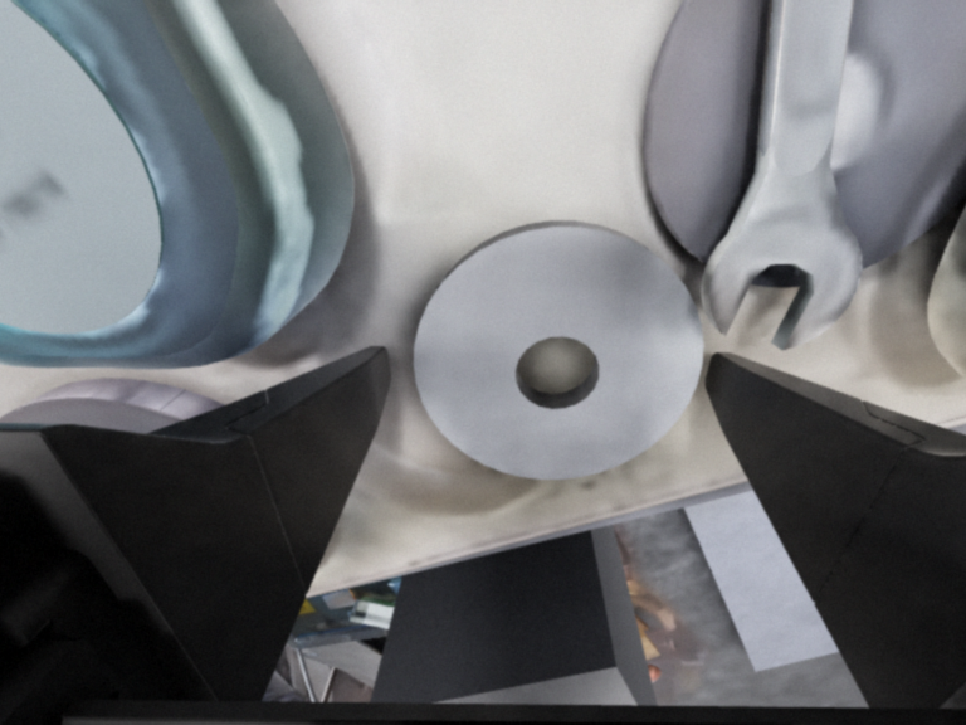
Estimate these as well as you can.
My fingers vs the spot at pixel (438, 680): how far apart, left to right? Roughly is fine. Say it as you would aloud.

Left: five centimetres.

Is the spot at pixel (627, 668) less than 29 centimetres from where the fingers end? Reply YES or NO.

YES.

Still short of the spot at pixel (438, 680) after the jaws advance 4.7 centimetres straight ahead? Reply YES or NO.

NO.

